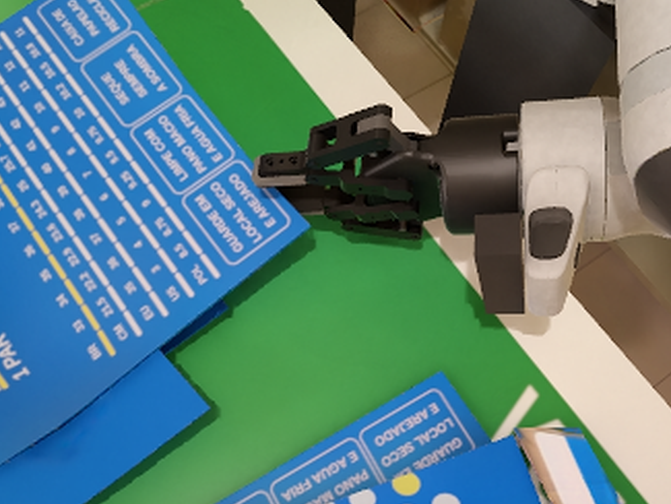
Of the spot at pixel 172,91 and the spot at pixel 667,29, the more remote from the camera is the spot at pixel 172,91.
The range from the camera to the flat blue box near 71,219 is 515 mm.
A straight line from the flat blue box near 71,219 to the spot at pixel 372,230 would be 215 mm long.
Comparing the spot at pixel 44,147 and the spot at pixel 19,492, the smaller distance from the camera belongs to the spot at pixel 19,492.
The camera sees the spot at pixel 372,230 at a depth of 514 mm.
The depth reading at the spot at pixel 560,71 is 592 mm.
